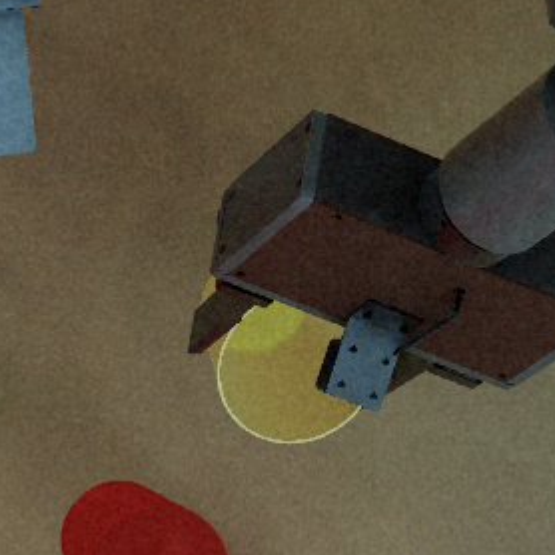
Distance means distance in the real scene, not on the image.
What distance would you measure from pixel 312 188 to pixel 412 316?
0.10m

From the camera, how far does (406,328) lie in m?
1.20

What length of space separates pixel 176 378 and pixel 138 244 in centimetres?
7.9

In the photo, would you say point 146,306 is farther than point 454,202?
Yes

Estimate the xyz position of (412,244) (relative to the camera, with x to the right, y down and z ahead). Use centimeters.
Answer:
(5.5, -1.4, 114.8)

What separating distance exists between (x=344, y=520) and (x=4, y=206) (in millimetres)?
261

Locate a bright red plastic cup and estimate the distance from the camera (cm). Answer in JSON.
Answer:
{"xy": [126, 548], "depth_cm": 133.0}

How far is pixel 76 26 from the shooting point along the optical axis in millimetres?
1532

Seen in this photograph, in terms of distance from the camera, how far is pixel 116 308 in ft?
4.81

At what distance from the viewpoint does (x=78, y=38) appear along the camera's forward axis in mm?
1529

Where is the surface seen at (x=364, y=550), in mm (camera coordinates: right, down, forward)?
(43, 135, 1392)

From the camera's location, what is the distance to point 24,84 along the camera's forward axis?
51.20 inches

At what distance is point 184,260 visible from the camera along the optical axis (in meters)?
1.47

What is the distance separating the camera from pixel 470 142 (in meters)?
1.12

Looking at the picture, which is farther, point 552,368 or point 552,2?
point 552,368

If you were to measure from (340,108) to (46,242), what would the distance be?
17.2cm

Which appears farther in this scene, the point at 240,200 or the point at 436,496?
the point at 436,496

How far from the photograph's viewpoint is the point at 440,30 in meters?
1.49
